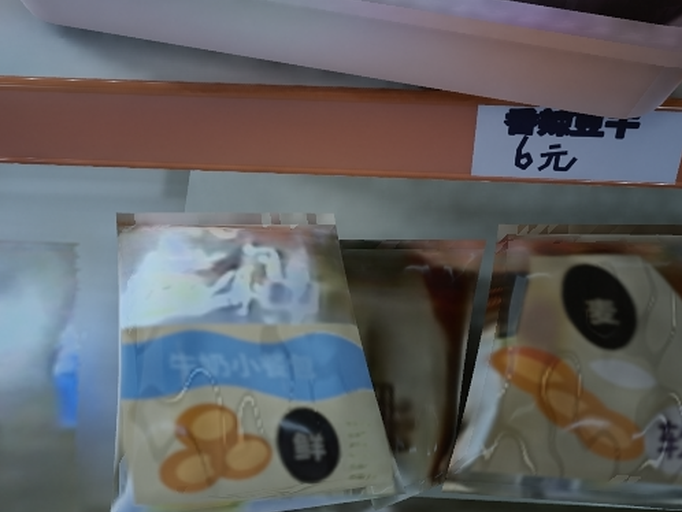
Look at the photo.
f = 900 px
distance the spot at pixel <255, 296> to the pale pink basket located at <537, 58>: 0.396m
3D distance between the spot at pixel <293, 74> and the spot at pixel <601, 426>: 0.448m
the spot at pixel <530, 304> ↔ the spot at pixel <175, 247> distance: 0.303m
